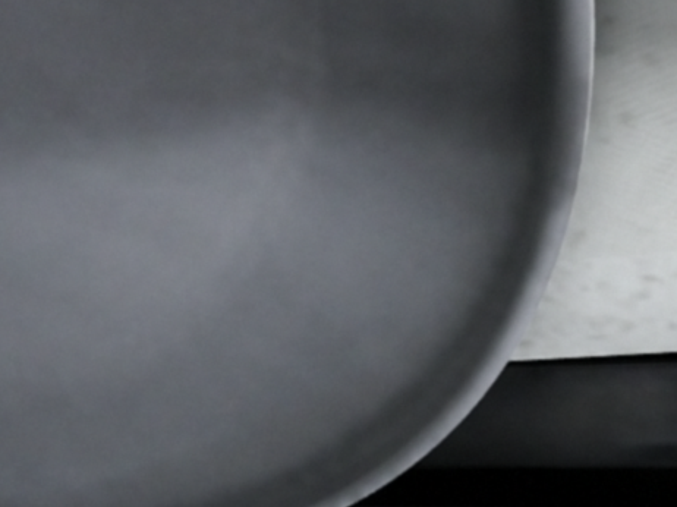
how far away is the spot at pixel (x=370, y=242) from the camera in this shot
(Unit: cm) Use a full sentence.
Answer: The spot at pixel (x=370, y=242) lies at roughly 17.3 centimeters from the camera.
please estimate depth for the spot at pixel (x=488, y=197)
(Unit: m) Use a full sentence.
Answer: Seen from the camera, the spot at pixel (x=488, y=197) lies at a depth of 0.157 meters.
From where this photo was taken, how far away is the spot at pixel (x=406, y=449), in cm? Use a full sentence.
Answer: In this image, the depth of the spot at pixel (x=406, y=449) is roughly 18.7 centimeters.
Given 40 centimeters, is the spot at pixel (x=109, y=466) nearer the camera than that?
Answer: Yes
